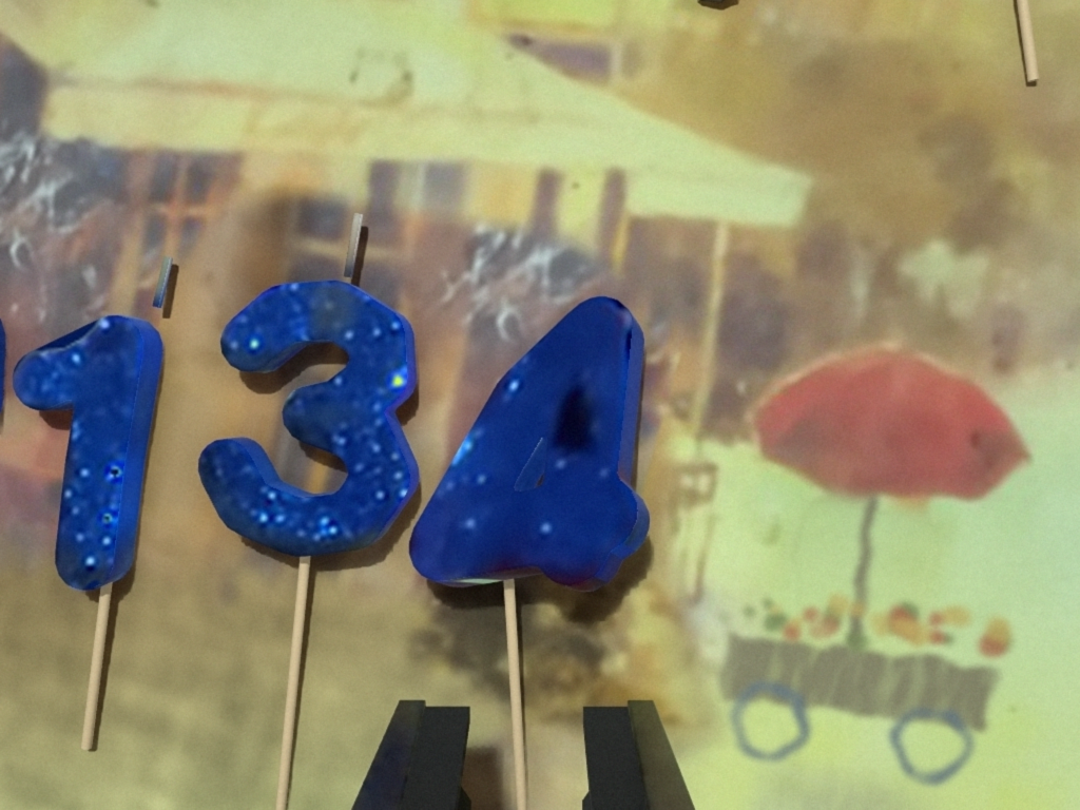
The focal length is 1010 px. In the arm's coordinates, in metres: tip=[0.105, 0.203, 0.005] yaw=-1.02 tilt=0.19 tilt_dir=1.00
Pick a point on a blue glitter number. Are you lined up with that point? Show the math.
Blue glitter number: at (109, 367)
Where the gripper would land: (541, 709)
Offset right in the image ≈ -0.084 m
Offset up in the image ≈ 0.068 m
Image right, in the arm's axes = (cos(yaw), sin(yaw)) = (cos(-1.02), sin(-1.02)) = (0.523, -0.852)
Image up, in the arm's axes = (-sin(yaw), cos(yaw)) = (0.852, 0.523)
Move = offset right × image right + offset up × image up = -0.084 × (0.523, -0.852) + 0.068 × (0.852, 0.523) = (0.014, 0.107) m
New position = tip + move = (0.105, 0.203) + (0.014, 0.107) = (0.119, 0.310) m
Length of the move = √(0.014² + 0.107²) = 0.108 m
Lined up (within 0.02 m)? 0.108 ≥ 0.02, so no
